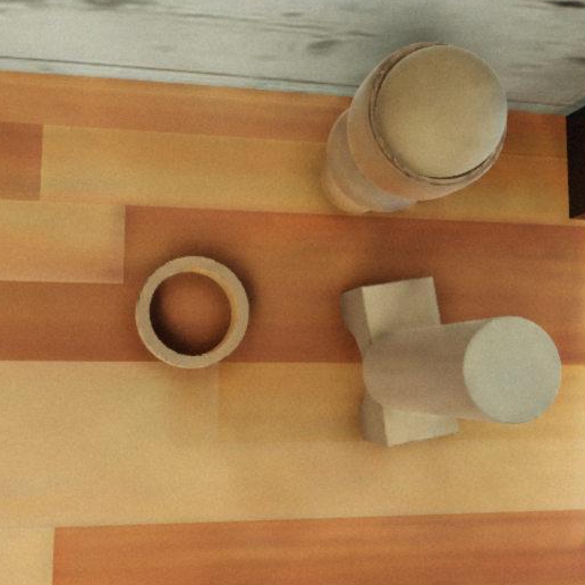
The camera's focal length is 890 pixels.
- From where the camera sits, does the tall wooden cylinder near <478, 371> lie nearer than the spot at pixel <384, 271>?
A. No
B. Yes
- B.
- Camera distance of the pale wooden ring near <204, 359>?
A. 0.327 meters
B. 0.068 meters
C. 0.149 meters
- A.
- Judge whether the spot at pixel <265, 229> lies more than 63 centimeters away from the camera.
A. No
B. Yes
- A.
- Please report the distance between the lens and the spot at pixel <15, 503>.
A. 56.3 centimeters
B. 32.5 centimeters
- B.
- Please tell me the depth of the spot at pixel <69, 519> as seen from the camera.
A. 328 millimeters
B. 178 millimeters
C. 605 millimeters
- A.
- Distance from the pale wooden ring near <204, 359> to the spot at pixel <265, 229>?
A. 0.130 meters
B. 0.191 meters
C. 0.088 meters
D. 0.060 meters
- D.
